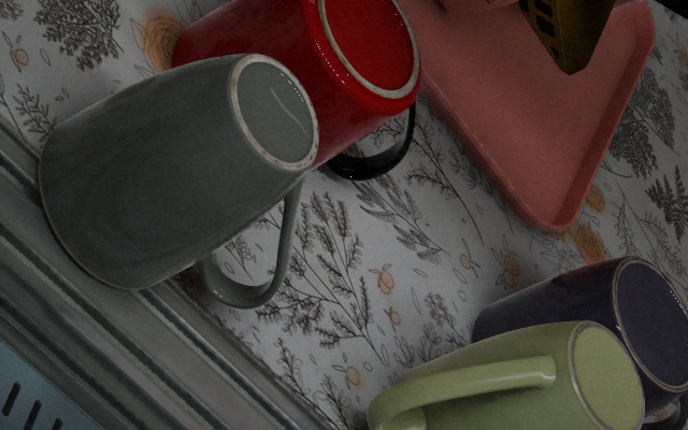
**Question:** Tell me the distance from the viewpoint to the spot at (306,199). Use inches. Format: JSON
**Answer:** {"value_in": 40.5}

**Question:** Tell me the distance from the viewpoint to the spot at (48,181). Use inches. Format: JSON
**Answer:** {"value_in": 34.9}

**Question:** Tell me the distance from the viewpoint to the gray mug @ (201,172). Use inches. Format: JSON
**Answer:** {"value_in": 33.4}

